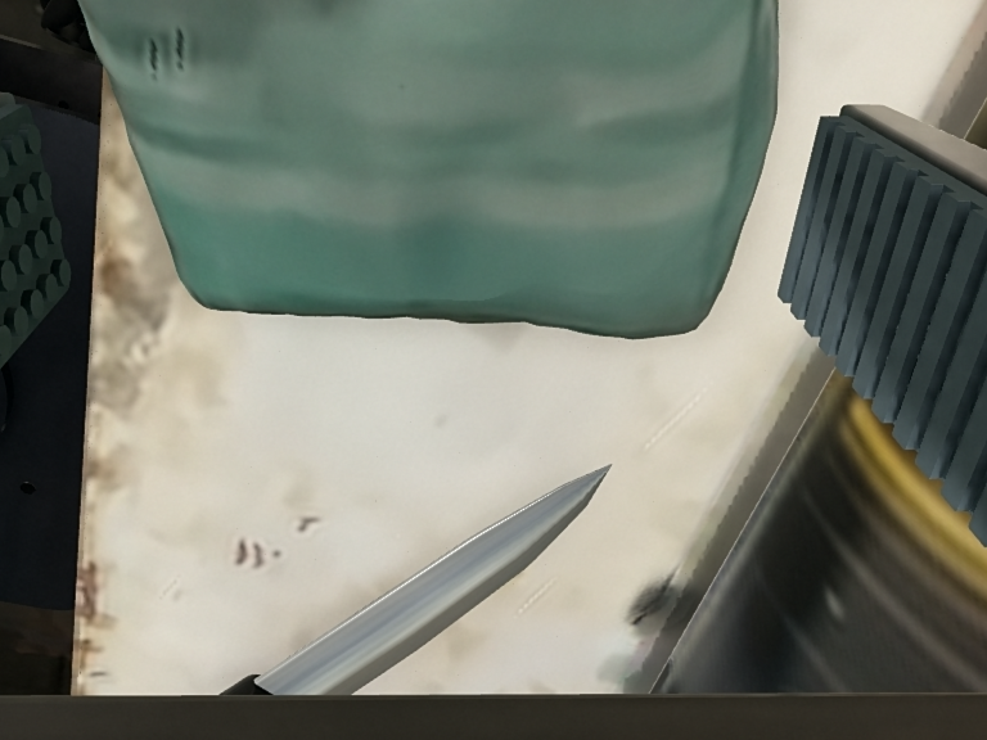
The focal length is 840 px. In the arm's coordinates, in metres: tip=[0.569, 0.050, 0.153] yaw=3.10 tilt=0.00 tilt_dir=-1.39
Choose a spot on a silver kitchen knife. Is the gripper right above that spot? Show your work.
Silver kitchen knife: pixel (460, 589)
Where the gripper would land: (429, 52)
Offset right in the picture ≈ 0.013 m
Offset up in the picture ≈ -0.184 m
Picture right, in the arm's axes = (cos(yaw), sin(yaw)) = (cos(3.10), sin(3.10)) = (-0.999, 0.042)
Picture up, in the arm's axes = (-sin(yaw), cos(yaw)) = (-0.042, -0.999)
Move = offset right · picture right + offset up · picture up = 0.013 · (-0.999, 0.042) + (-0.184) · (-0.042, -0.999) = (-0.005, 0.184) m
New position = tip + move = (0.569, 0.050) + (-0.005, 0.184) = (0.564, 0.234) m
Distance to move = √((-0.005)² + 0.184²) = 0.184 m
Lined up (within 0.02 m)? 0.184 ≥ 0.02, so no
